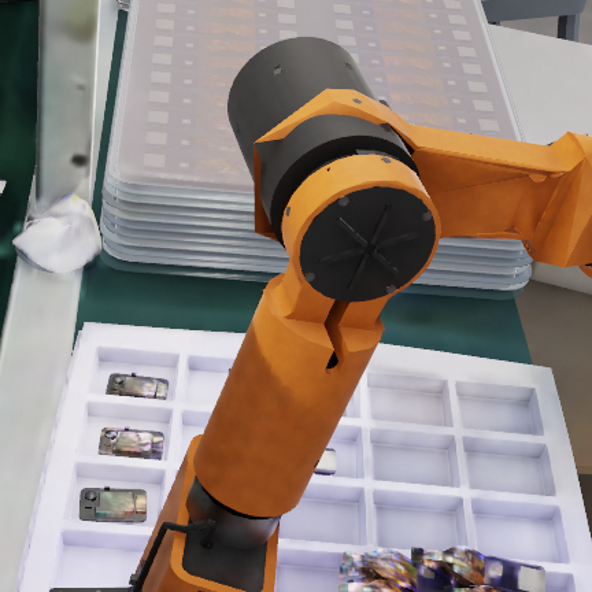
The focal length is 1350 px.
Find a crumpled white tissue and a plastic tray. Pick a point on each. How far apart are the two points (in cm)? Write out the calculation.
Crumpled white tissue: at (66, 245), depth ≈ 97.3 cm
Plastic tray: at (236, 276), depth ≈ 99.8 cm
Gap in the image plane ≈ 12.3 cm
Depth gap = 99.8 - 97.3 = 2.5 cm
Distance = √(gap in the image plane² + depth gap²) = √(12.3² + 2.5²) = 12.6 cm
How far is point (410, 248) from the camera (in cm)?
44.8
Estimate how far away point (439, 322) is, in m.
0.98
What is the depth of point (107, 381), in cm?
88.9
